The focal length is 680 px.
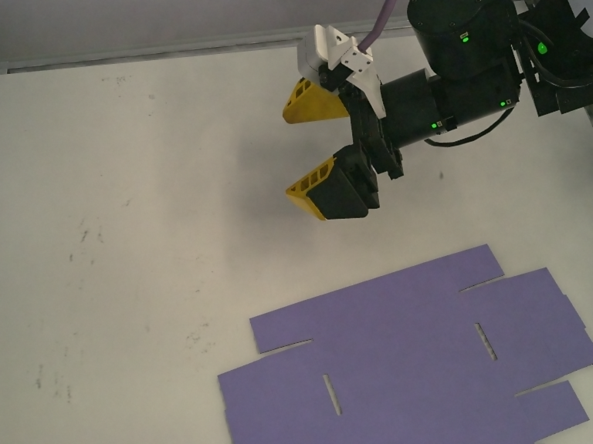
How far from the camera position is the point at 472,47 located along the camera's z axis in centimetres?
49.1

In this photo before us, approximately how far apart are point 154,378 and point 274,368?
0.102 m

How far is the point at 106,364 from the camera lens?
0.588 meters

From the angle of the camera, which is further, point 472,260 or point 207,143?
point 207,143

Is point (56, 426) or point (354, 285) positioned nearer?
point (56, 426)

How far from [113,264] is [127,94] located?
213 mm

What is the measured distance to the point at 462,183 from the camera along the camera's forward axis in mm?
686

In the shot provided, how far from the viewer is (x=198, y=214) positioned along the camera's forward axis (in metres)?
0.669

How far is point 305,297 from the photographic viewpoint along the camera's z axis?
0.620 m

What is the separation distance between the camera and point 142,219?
66.6cm

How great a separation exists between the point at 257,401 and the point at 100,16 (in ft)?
1.671

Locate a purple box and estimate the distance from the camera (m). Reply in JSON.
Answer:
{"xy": [391, 365], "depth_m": 0.583}

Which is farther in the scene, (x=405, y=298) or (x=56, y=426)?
(x=405, y=298)

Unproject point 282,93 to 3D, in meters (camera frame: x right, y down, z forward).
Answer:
(-0.016, -0.142, 0.751)

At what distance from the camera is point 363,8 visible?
86.6cm

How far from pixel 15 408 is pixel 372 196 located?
0.346 meters

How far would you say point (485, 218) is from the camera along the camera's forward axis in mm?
664

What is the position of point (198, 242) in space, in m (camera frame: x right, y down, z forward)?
(-0.094, 0.020, 0.652)
